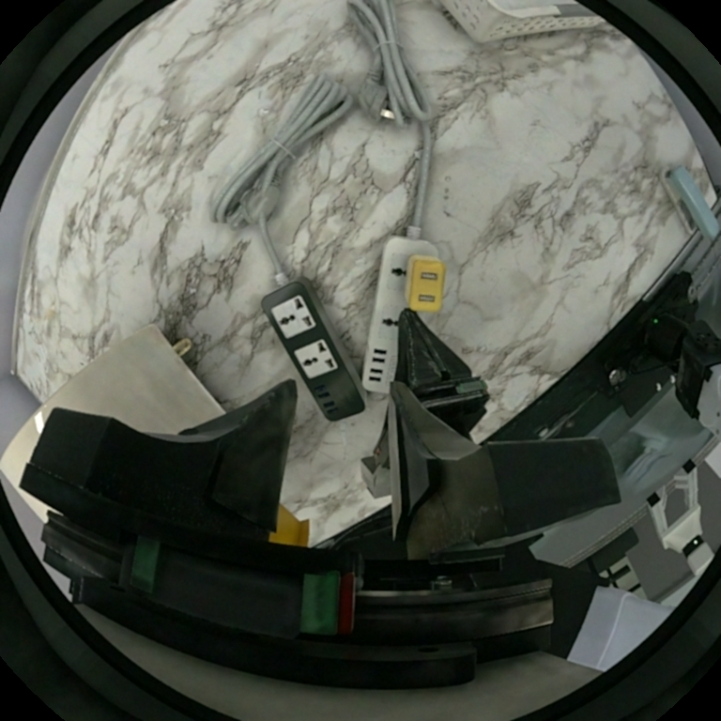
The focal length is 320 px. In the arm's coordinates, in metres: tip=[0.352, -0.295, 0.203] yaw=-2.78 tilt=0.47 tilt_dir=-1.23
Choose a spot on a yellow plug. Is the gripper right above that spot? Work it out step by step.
Yellow plug: at (426, 296)
Where the gripper would land: (360, 286)
Gap right in the picture: about 0.056 m
Gap up in the picture: about 0.010 m (measured in the arm's xy plane; from this camera angle, the point appears below the landing spot)
Picture right, in the arm's axes = (cos(yaw), sin(yaw)) = (cos(-2.78), sin(-2.78)) = (-0.935, -0.354)
Picture up, in the arm's axes = (-sin(yaw), cos(yaw)) = (0.354, -0.935)
Move = gap right * picture right + gap up * picture up = 0.056 * (-0.935, -0.354) + 0.010 * (0.354, -0.935) = (-0.049, -0.029) m
New position = tip + move = (0.352, -0.295) + (-0.049, -0.029) = (0.303, -0.324) m
Distance to move = sqrt((-0.049)^2 + (-0.029)^2) = 0.057 m
Lined up (within 0.02 m)? 0.057 >= 0.02, so no
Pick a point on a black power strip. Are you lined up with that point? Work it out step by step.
Black power strip: at (336, 399)
Where the gripper would land: (360, 286)
Gap right in the picture: about -0.024 m
Gap up in the picture: about -0.116 m
Picture right, in the arm's axes = (cos(yaw), sin(yaw)) = (cos(-2.78), sin(-2.78)) = (-0.935, -0.354)
Picture up, in the arm's axes = (-sin(yaw), cos(yaw)) = (0.354, -0.935)
Move = gap right * picture right + gap up * picture up = -0.024 * (-0.935, -0.354) + (-0.116) * (0.354, -0.935) = (-0.019, 0.117) m
New position = tip + move = (0.352, -0.295) + (-0.019, 0.117) = (0.333, -0.178) m
Distance to move = sqrt((-0.019)^2 + 0.117^2) = 0.119 m
Lined up (within 0.02 m)? 0.119 >= 0.02, so no
